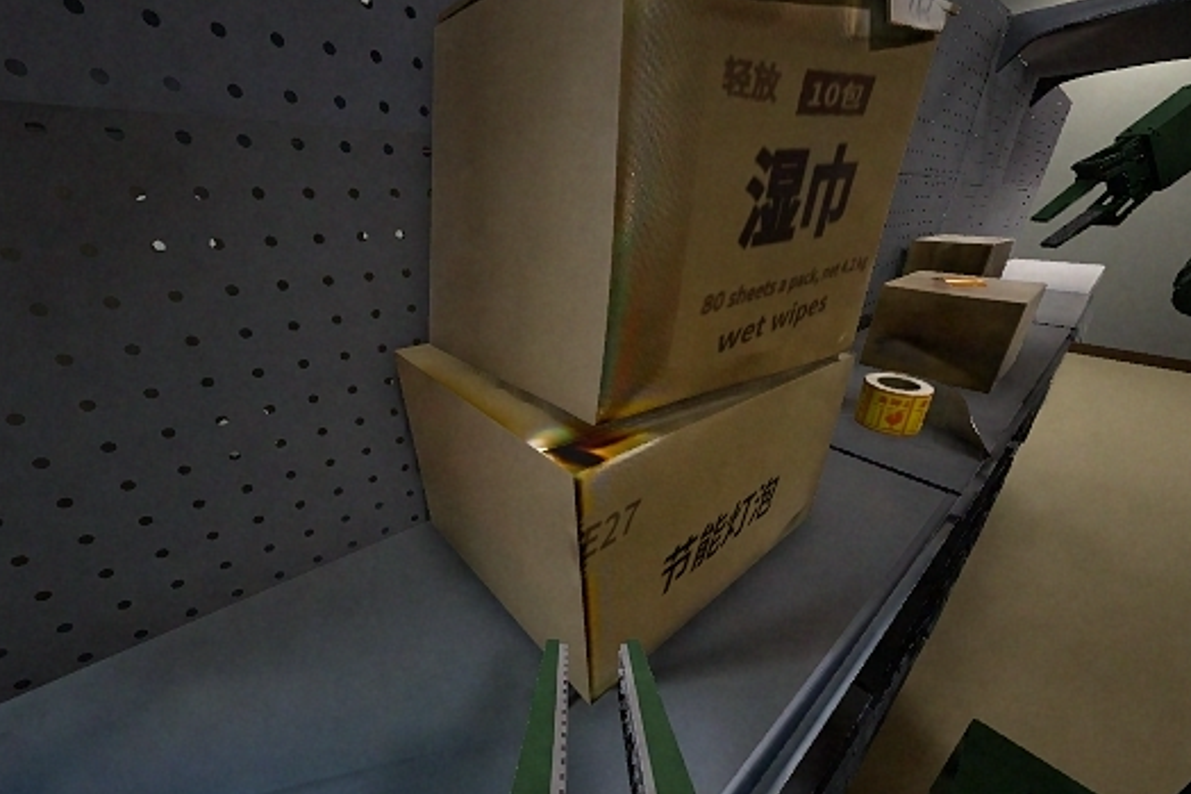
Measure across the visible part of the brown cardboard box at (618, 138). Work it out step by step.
Real size: about 26.9 cm
Edge pixels: (434, 79), (883, 223)
Size in the image = sqrt((883 - 434)^2 + (223 - 79)^2) = 472 px
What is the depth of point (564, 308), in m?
0.20
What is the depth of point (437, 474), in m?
0.31
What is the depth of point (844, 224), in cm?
24.9
